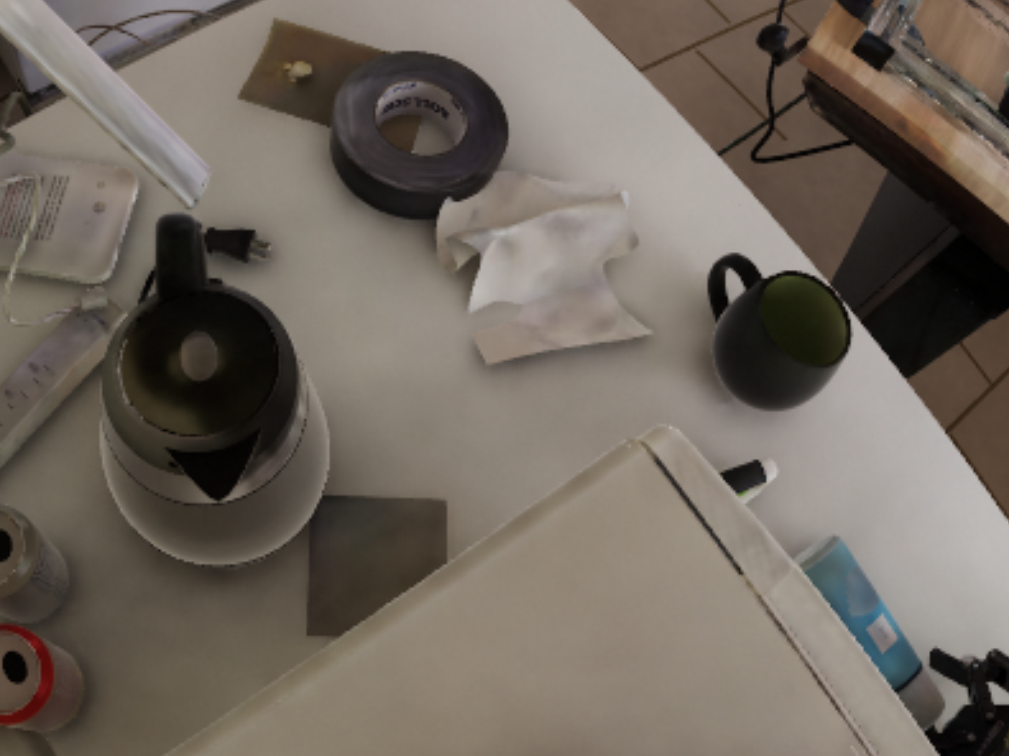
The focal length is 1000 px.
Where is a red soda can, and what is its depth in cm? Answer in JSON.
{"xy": [37, 690], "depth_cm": 59.1}
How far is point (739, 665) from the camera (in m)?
0.445
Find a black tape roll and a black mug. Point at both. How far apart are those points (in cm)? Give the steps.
Black tape roll: pixel (425, 85), depth ≈ 85.2 cm
Black mug: pixel (775, 328), depth ≈ 84.1 cm
Offset across the image ≈ 37.8 cm
Depth offset = 85.2 - 84.1 = 1.1 cm
Straight-line distance = sqrt(offset across the image^2 + depth offset^2) = sqrt(37.8^2 + 1.1^2) = 37.8 cm
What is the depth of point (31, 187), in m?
0.819
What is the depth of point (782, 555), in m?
0.466
